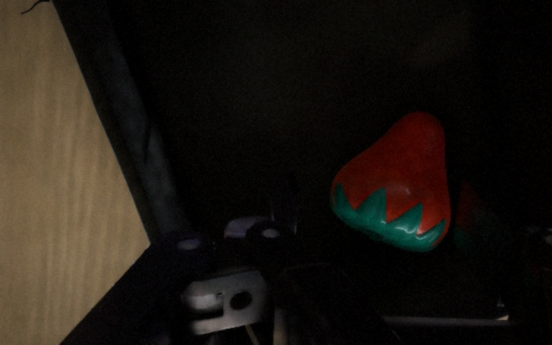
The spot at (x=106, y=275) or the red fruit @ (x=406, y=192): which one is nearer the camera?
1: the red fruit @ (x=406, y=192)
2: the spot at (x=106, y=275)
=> 1
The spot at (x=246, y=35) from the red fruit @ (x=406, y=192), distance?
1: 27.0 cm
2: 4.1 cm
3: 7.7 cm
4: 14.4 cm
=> 3
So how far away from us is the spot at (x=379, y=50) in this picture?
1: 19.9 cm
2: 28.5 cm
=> 1
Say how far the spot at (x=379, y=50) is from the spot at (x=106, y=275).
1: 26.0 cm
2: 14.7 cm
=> 2
